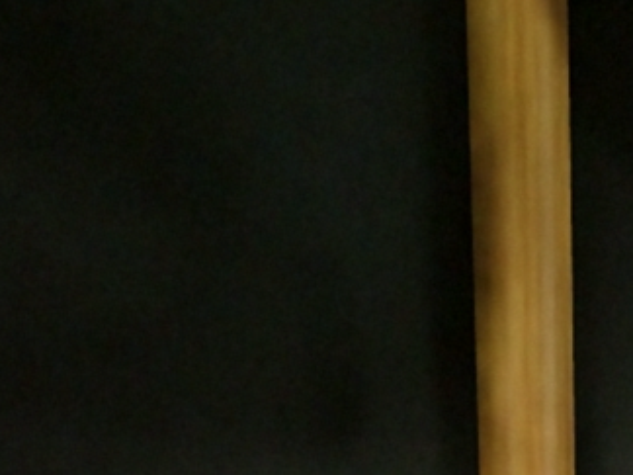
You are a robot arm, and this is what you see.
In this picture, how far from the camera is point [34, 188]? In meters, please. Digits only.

0.111

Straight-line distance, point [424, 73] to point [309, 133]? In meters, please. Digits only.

0.011

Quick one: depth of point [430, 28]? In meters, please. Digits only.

0.112

